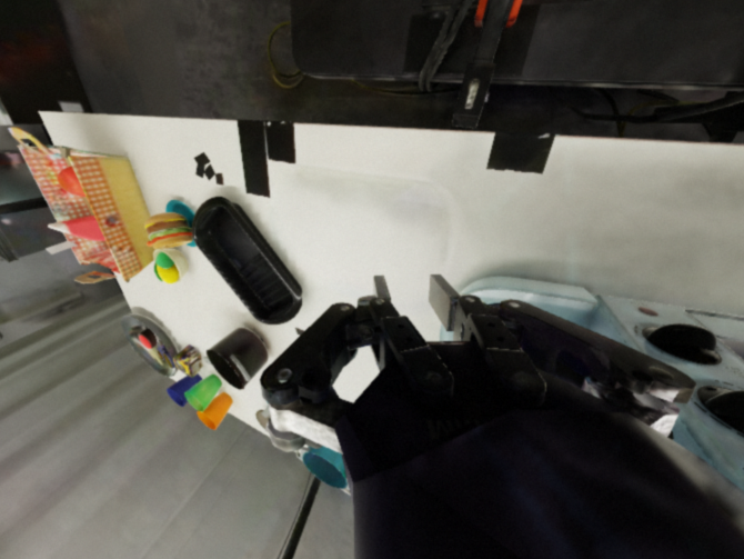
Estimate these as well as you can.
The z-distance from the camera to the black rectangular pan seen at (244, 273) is 19.7 inches.
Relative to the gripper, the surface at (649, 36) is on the right.
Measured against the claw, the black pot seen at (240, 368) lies left.
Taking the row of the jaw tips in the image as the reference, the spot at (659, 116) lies above it.
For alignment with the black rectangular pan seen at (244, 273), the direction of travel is left.
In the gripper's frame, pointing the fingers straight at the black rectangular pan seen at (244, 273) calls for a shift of 10.0 inches left and 4.4 inches down.
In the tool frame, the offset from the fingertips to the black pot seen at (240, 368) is 10.0 inches left, 11.0 inches down and 9.2 inches forward.
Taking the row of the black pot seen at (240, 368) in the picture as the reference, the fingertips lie above it.
